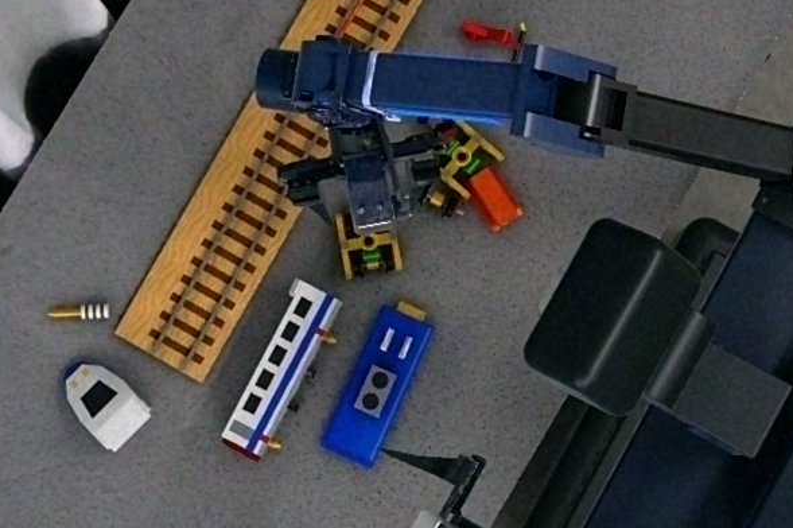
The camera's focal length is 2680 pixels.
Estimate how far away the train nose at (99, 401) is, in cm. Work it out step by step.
Physical size ≈ 6.0 cm
Opposite edges: (80, 420), (121, 380)
Size in the image = √((121 − 80)² + (420 − 380)²) = 57 px
Distance = focal length × physical size ÷ size in the image = 2680 × 6.0 ÷ 57 = 282.1 cm
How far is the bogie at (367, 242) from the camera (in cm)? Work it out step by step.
Physical size ≈ 6.0 cm
Opposite edges: (340, 248), (397, 237)
Size in the image = √((397 − 340)² + (248 − 237)²) = 58 px
Distance = focal length × physical size ÷ size in the image = 2680 × 6.0 ÷ 58 = 277.2 cm
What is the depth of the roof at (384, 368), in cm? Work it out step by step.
Physical size ≈ 17.3 cm
Opposite edges: (345, 457), (412, 307)
Size in the image = √((412 − 345)² + (457 − 307)²) = 164 px
Distance = focal length × physical size ÷ size in the image = 2680 × 17.3 ÷ 164 = 282.7 cm
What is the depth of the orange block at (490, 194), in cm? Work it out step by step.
Physical size ≈ 6.0 cm
Opposite edges: (477, 173), (508, 222)
Size in the image = √((508 − 477)² + (222 − 173)²) = 58 px
Distance = focal length × physical size ÷ size in the image = 2680 × 6.0 ÷ 58 = 277.2 cm
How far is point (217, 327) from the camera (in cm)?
282.5
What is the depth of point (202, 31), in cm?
286.4
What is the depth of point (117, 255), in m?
2.841
